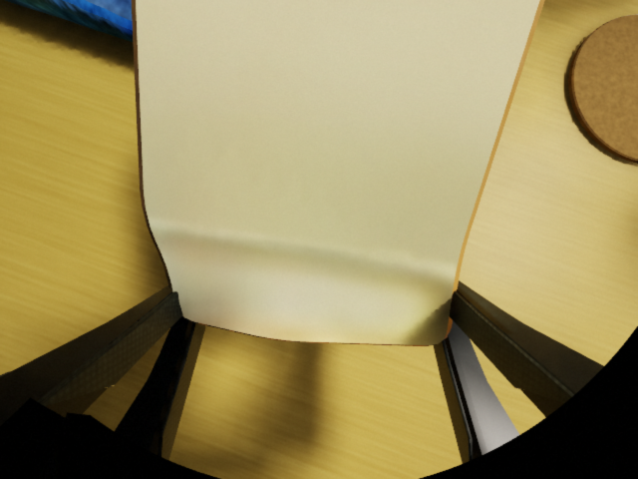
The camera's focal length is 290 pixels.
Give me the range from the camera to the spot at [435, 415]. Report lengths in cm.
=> About 17.3 cm
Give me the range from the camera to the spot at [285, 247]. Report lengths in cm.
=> About 8.6 cm
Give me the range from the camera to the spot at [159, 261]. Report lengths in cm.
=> About 18.2 cm
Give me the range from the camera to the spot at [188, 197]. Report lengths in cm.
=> About 8.2 cm
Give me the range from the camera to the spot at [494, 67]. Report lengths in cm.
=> About 7.1 cm
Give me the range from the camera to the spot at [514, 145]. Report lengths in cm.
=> About 18.9 cm
